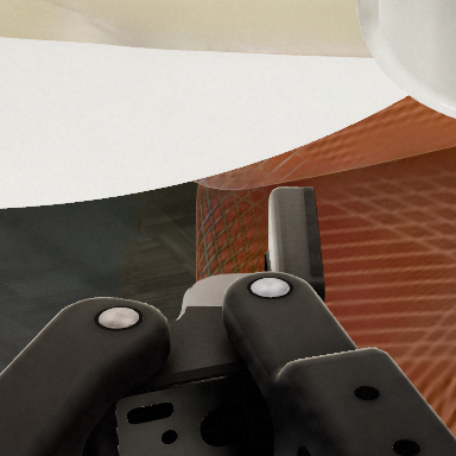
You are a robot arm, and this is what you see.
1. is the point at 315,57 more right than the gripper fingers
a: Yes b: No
b
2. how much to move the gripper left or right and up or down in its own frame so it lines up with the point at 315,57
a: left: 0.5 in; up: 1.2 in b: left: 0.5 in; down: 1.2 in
b
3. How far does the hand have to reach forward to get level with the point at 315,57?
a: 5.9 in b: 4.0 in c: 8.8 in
c
